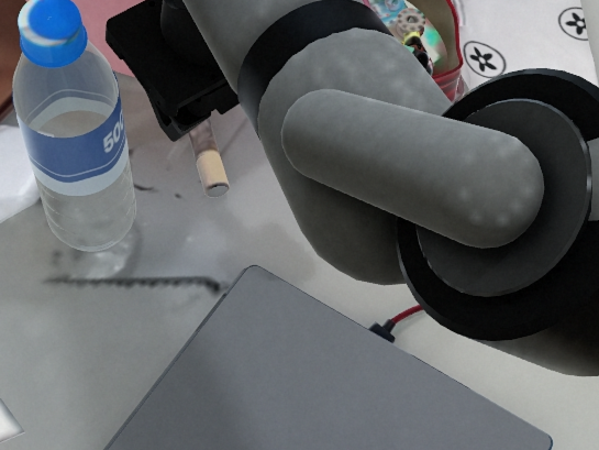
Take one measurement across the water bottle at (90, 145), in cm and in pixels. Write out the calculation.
Actual span ≈ 5.3 cm
Opposite edges: (28, 157), (126, 139)
Span in the image = √((126 - 28)² + (157 - 139)²) = 100 px
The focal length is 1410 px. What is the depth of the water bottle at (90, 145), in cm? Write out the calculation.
Distance from the camera = focal length · actual span / span in the image = 1410 · 5.3 / 100 = 74.7 cm
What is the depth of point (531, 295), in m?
0.419
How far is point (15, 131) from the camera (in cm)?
88.9
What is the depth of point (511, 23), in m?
0.945
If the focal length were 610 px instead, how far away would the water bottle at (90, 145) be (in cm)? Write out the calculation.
Distance from the camera = focal length · actual span / span in the image = 610 · 5.3 / 100 = 32.3 cm
